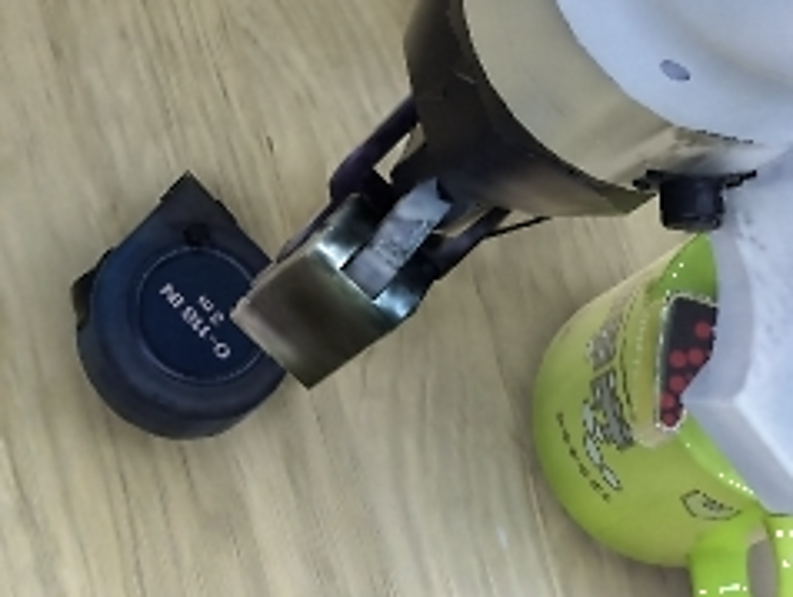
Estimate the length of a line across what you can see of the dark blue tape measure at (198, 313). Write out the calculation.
Physical size ≈ 6.2 cm
Edges: (106, 403), (263, 251)
Apparent size = √((263 - 106)² + (403 - 251)²) = 219 px
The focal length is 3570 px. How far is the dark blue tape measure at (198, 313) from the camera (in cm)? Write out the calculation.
Depth = focal length × physical size / apparent size = 3570 × 6.2 / 219 = 101.1 cm
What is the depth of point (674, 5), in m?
0.663
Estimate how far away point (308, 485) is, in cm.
103.7
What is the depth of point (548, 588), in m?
1.046
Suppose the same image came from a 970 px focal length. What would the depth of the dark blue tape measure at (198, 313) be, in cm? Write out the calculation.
Depth = focal length × physical size / apparent size = 970 × 6.2 / 219 = 27.5 cm
